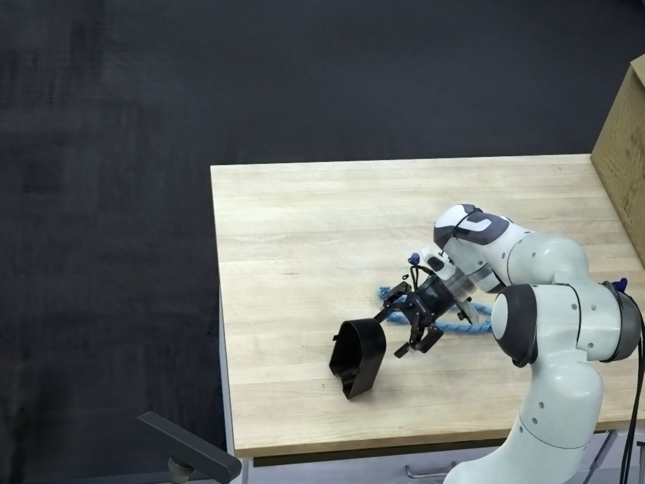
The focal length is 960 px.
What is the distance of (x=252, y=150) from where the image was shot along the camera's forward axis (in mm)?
3750

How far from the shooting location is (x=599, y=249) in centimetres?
233.0

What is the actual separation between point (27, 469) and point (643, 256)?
5.828 ft

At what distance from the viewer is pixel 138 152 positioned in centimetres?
368.8

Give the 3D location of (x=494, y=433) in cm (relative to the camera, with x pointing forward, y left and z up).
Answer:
(195.7, -35.1, -39.0)

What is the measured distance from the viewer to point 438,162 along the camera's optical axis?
2.496 meters

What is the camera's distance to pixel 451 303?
189.7 cm

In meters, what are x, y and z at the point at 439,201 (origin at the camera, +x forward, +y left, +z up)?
(2.395, -0.292, 0.100)

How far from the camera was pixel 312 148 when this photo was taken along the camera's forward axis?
12.439 ft

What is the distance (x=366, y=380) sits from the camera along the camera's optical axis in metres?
1.945

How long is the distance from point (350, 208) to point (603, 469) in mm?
840

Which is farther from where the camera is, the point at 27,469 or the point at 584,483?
the point at 27,469

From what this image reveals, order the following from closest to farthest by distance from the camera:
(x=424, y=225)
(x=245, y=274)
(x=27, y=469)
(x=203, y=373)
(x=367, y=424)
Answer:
(x=367, y=424)
(x=245, y=274)
(x=424, y=225)
(x=27, y=469)
(x=203, y=373)

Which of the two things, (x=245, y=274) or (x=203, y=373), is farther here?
(x=203, y=373)

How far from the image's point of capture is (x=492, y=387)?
2.020 metres

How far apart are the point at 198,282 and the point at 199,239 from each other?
0.200 m

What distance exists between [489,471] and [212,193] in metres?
1.122
